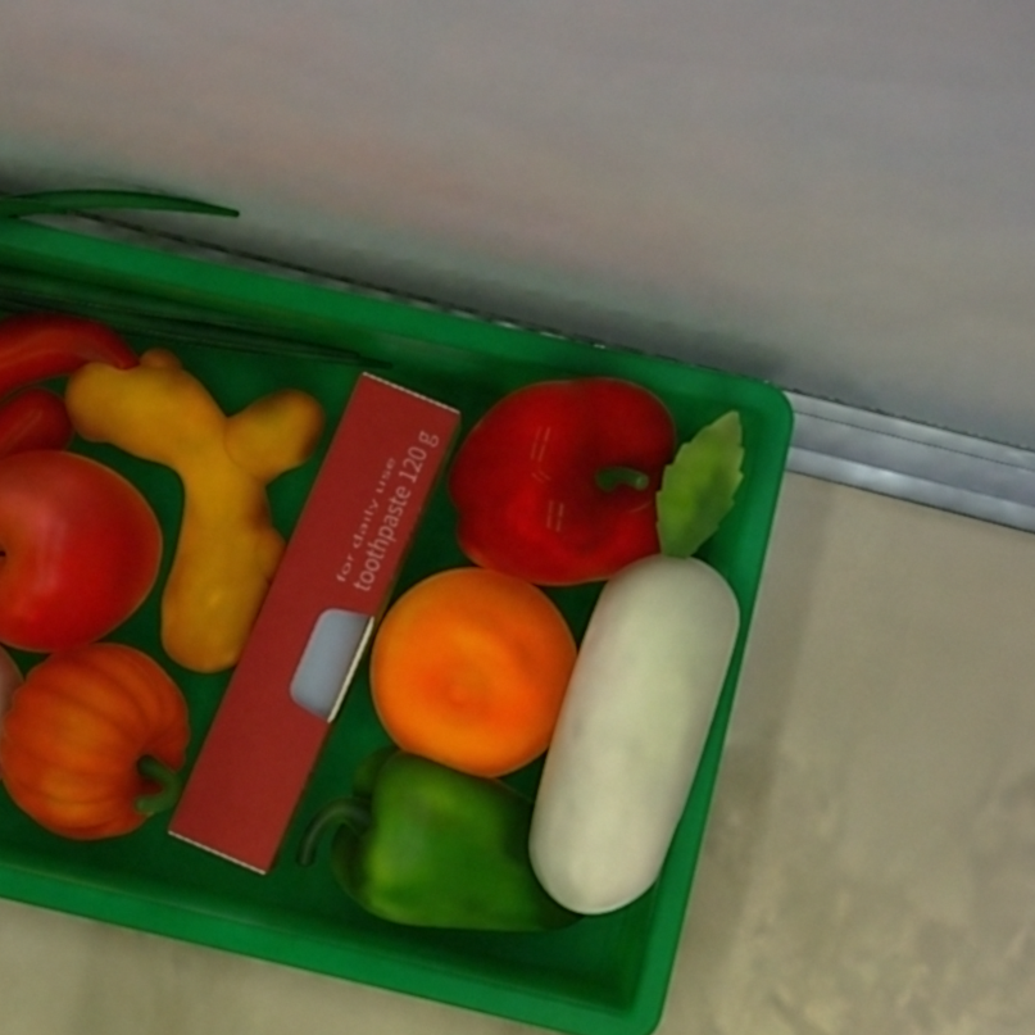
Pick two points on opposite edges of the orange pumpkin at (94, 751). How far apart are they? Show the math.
True span ≈ 7.3 cm
Edges: (94, 645), (94, 838)
Span in the image = 838 - 645 = 193 px
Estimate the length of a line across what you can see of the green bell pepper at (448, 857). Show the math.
True span ≈ 5.9 cm
Edges: (425, 925), (478, 774)
Span in the image = sqrt((478 - 425)^2 + (925 - 774)^2) = 160 px
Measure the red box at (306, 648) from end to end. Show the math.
True span ≈ 18.7 cm
Edges: (220, 853), (414, 393)
Span in the image = sqrt((414 - 220)^2 + (853 - 393)^2) = 499 px
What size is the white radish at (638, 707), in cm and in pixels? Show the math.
True span ≈ 18.7 cm
Edges: (575, 910), (731, 411)
Span in the image = sqrt((731 - 575)^2 + (910 - 411)^2) = 523 px
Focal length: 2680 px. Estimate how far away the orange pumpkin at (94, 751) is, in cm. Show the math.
Distance from the camera = focal length * true span / span in the image = 2680 * 7.3 / 193 = 101.4 cm
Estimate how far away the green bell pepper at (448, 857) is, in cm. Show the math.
Distance from the camera = focal length * true span / span in the image = 2680 * 5.9 / 160 = 98.8 cm
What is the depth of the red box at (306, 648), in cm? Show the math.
Distance from the camera = focal length * true span / span in the image = 2680 * 18.7 / 499 = 100.4 cm
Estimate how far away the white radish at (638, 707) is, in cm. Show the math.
Distance from the camera = focal length * true span / span in the image = 2680 * 18.7 / 523 = 95.8 cm
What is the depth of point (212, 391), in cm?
105.9
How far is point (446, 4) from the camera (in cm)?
66.6
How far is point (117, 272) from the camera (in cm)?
100.2
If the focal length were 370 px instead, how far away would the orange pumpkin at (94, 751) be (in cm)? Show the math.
Distance from the camera = focal length * true span / span in the image = 370 * 7.3 / 193 = 14.0 cm
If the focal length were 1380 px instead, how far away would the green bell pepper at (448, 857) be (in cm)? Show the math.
Distance from the camera = focal length * true span / span in the image = 1380 * 5.9 / 160 = 50.9 cm
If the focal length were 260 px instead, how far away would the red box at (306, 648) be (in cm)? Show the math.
Distance from the camera = focal length * true span / span in the image = 260 * 18.7 / 499 = 9.7 cm
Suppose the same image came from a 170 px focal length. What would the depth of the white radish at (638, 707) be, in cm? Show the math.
Distance from the camera = focal length * true span / span in the image = 170 * 18.7 / 523 = 6.1 cm
